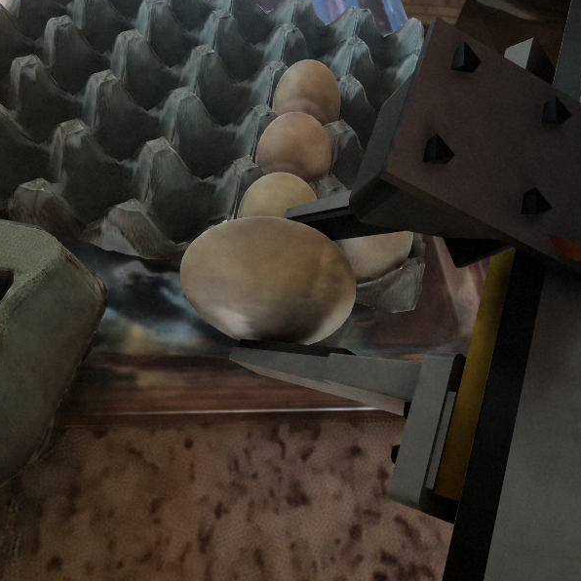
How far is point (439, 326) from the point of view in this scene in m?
0.300

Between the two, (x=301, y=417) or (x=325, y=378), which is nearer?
(x=325, y=378)

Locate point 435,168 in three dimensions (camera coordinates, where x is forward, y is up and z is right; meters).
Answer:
(0.068, 0.016, 0.019)

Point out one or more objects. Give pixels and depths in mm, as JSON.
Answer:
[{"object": "pale egg", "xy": [279, 279], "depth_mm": 145}]

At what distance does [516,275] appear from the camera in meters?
0.085

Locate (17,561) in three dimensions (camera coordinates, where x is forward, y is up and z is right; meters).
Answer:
(0.209, -0.112, -0.113)

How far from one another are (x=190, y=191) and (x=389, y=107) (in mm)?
223

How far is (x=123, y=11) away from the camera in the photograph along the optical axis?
1.314 feet

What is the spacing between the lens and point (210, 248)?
0.156m

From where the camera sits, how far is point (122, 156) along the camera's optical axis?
1.064 ft

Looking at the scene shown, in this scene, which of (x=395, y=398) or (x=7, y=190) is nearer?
(x=395, y=398)

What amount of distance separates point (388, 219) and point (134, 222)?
7.50 inches

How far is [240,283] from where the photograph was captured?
0.148 metres

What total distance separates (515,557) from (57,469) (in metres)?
0.218

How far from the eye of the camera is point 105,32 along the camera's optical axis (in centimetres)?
37.3

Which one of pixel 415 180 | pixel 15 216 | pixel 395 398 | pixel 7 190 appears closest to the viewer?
pixel 415 180

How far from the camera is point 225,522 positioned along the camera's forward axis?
229mm

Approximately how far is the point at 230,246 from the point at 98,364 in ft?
0.442
